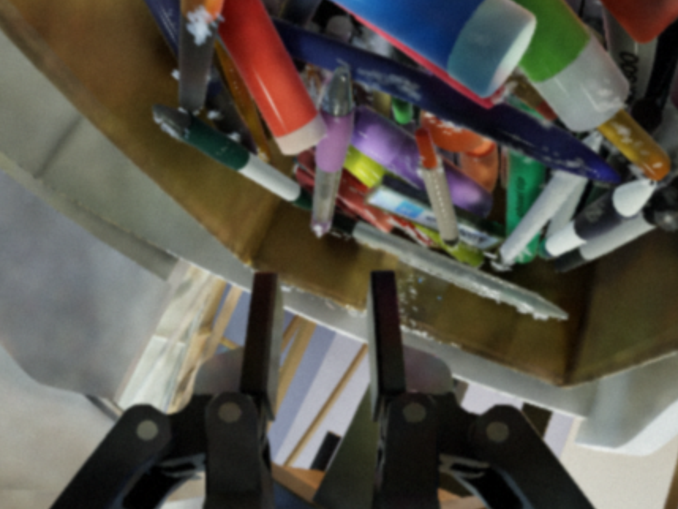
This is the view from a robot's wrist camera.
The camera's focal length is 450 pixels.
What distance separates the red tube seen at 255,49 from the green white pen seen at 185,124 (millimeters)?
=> roughly 54 millimeters
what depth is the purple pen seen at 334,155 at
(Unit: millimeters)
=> roughly 154 millimeters
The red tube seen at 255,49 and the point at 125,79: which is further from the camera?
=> the point at 125,79
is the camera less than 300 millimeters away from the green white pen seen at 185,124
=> yes
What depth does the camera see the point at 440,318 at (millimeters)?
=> roughly 233 millimeters
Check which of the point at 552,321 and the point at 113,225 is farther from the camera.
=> the point at 113,225
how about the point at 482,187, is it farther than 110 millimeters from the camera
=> yes
